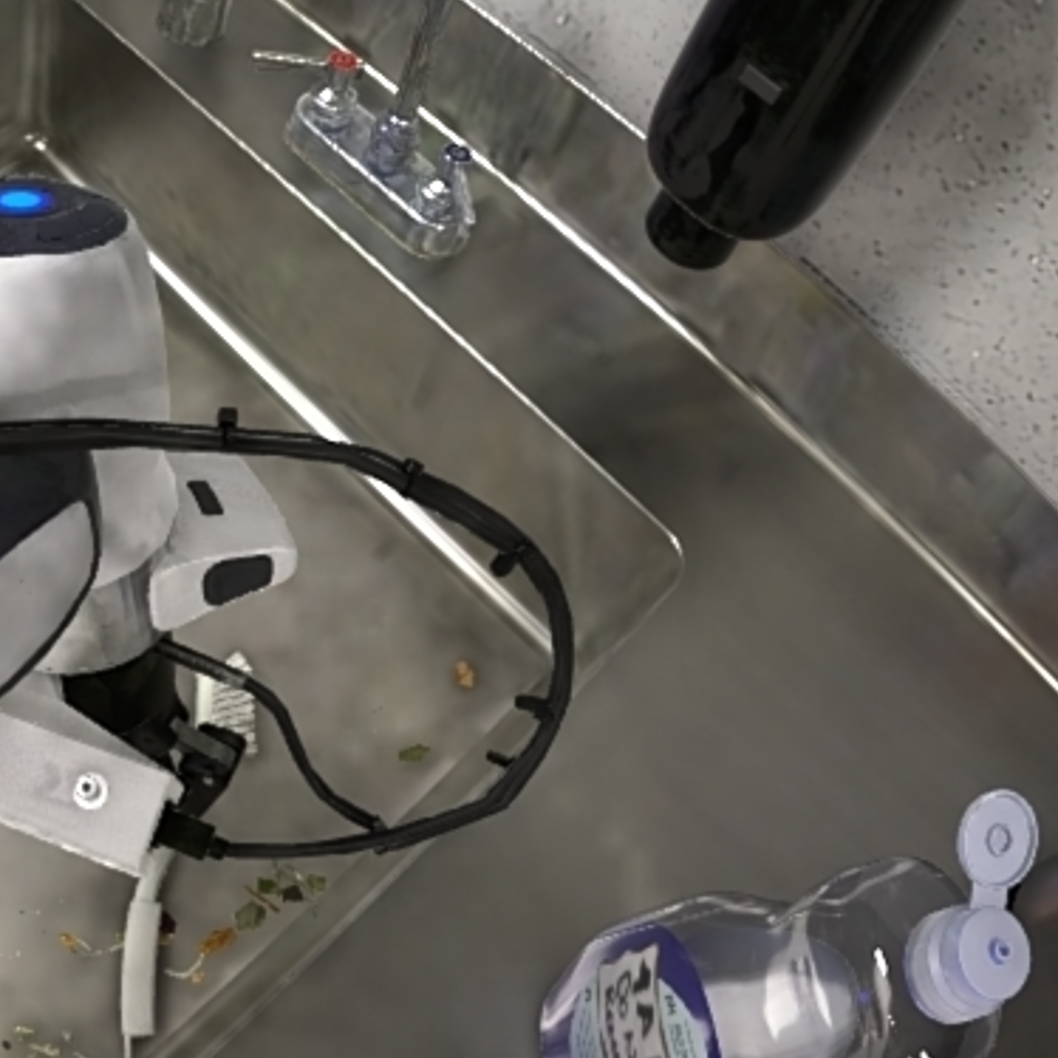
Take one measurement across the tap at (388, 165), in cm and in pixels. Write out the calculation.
Real span ≈ 6.3 cm
Endpoints: (355, 203), (421, 129)
Span in pixels = √((421 - 355)² + (203 - 129)²) = 99 px
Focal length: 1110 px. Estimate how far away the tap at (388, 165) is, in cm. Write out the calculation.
Distance = focal length × real span / span in pixels = 1110 × 6.3 / 99 = 70.6 cm
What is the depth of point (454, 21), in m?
0.698
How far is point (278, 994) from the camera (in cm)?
42.9
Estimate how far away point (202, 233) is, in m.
0.777
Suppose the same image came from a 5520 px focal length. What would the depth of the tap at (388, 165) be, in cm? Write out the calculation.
Distance = focal length × real span / span in pixels = 5520 × 6.3 / 99 = 351.3 cm
